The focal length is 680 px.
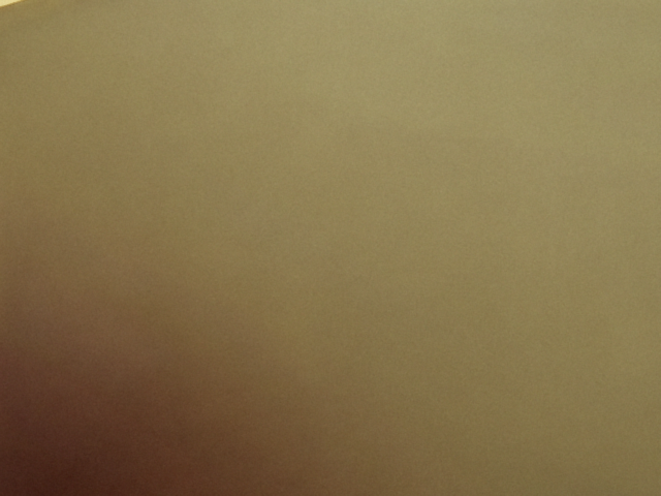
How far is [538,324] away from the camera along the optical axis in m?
0.095

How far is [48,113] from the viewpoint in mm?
95

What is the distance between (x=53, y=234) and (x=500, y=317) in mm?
64

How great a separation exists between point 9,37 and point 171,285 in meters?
0.041

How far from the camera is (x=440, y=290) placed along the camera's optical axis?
95 mm

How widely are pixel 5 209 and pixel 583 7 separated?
3.34 inches

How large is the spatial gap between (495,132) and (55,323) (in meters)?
0.067

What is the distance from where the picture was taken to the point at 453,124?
9.4 centimetres

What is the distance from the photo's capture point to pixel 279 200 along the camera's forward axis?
0.312 feet

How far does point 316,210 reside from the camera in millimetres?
95

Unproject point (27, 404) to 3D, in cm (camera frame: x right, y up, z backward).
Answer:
(-4.3, -2.2, -9.6)

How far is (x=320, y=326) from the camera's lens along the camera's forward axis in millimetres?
95

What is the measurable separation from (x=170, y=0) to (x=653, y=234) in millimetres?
74

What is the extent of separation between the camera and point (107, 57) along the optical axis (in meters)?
0.095

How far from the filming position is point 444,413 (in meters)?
0.095

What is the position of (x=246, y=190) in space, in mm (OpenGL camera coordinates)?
(-12, 8, -95)

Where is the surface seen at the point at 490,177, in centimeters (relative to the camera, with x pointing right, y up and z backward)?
(2.2, 1.0, -9.4)

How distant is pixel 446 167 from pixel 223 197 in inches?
1.23
